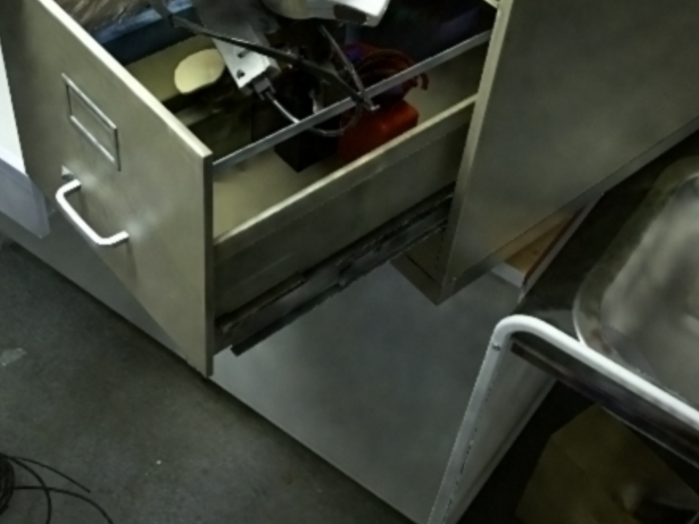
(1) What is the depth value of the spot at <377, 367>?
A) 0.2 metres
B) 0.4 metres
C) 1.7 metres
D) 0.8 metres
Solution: C)
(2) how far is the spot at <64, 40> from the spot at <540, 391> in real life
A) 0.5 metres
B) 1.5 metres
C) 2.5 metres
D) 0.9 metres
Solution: B)
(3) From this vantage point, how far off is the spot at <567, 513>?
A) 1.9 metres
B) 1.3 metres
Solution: A)
